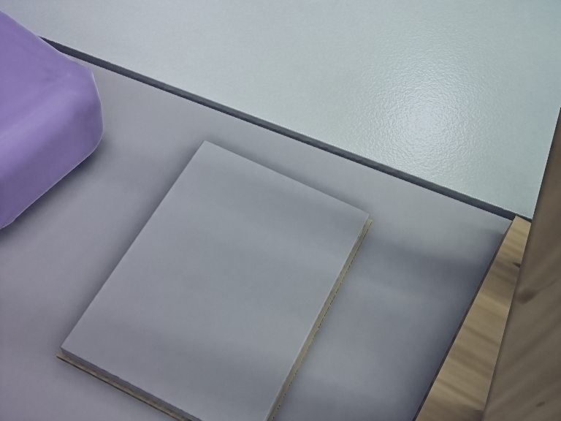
3D distance between the surface at column 177, row 317 and the flat square slab at column 258, row 283 (metres): 0.045
3D distance between the surface at column 493, row 113 and the surface at column 344, row 121 (metres): 0.097
3D distance between the surface at column 28, row 89 and the surface at column 206, row 62 (metres): 0.138
